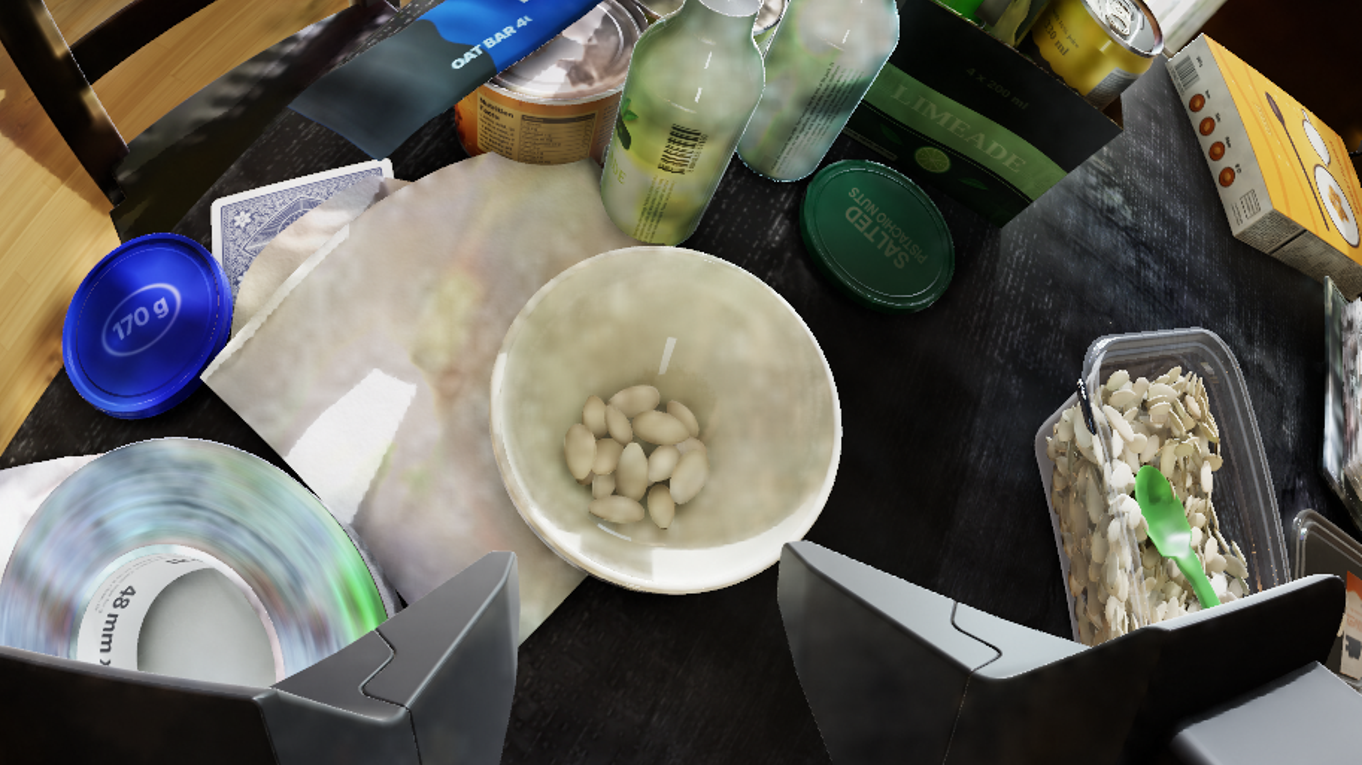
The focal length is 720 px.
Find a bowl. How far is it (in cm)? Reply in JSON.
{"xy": [761, 360], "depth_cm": 26.0}
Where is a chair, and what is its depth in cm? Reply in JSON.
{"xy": [224, 127], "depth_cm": 63.6}
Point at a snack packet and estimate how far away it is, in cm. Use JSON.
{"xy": [509, 6], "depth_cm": 26.2}
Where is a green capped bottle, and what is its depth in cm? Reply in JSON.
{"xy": [675, 69], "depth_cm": 21.6}
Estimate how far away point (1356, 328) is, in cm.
33.5
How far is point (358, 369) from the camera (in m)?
0.271
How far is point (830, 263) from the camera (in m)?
0.320
